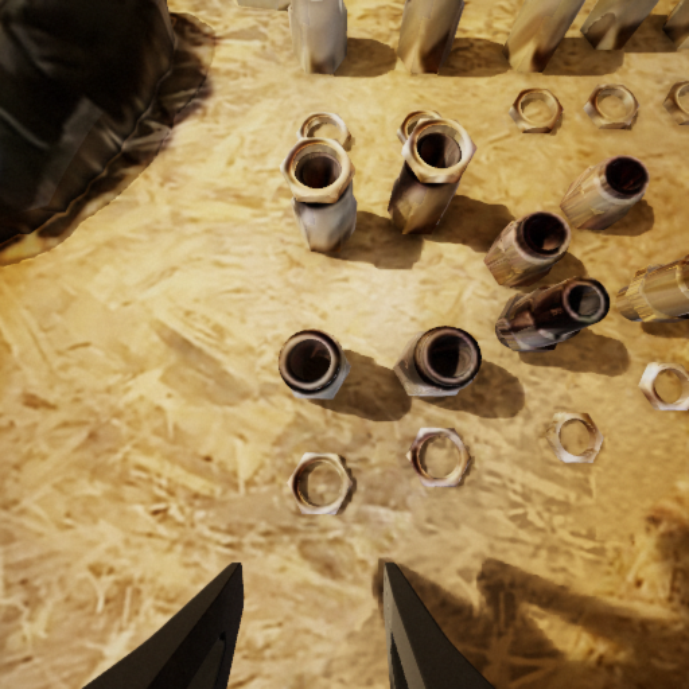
Prompt: vertical offset of the surface at (146, 58) from the tool axis in the end effector's frame? Use mm. Answer in a sentence.
Response: For the arm to point straight at the surface at (146, 58), its up/down shift in the gripper's own frame is 190 mm up.

Prompt: vertical offset of the dark bushing seen at (540, 311) from the tool axis in the end effector's frame? Use mm. Answer in a sentence.
Response: For the arm to point straight at the dark bushing seen at (540, 311), its up/down shift in the gripper's own frame is 70 mm up.

Prompt: vertical offset of the surface at (424, 2) from the tool axis in the end effector's frame? Use mm. Answer in a sentence.
Response: For the arm to point straight at the surface at (424, 2), its up/down shift in the gripper's own frame is 209 mm up.

Prompt: vertical offset of the surface at (442, 187) from the tool axis in the end effector's frame? Use mm. Answer in a sentence.
Response: For the arm to point straight at the surface at (442, 187), its up/down shift in the gripper's own frame is 119 mm up.

Prompt: Is the target, the dark bushing seen at (540, 311), left or right of where the fingers are? Answer in a sentence.
Response: To center on the dark bushing seen at (540, 311), the arm must translate right.

Prompt: How far must the arm move sideways so the gripper is aligned with the surface at (442, 187)? Use mm. Answer in a sentence.
Response: Compared with the fingertips, the surface at (442, 187) sits off to the side by 49 mm to the right.

Prompt: fingertips to the lock ring seen at (302, 502), forward component along the approach axis only? Use mm. Answer in a sentence.
Response: Depth-wise, along the approach, the lock ring seen at (302, 502) lies in front of the fingers by 53 mm.

Prompt: Do we move right or left to line up with the surface at (146, 58)? Answer in a sentence.
Response: To bring the tool in line with the surface at (146, 58), nudge it left.

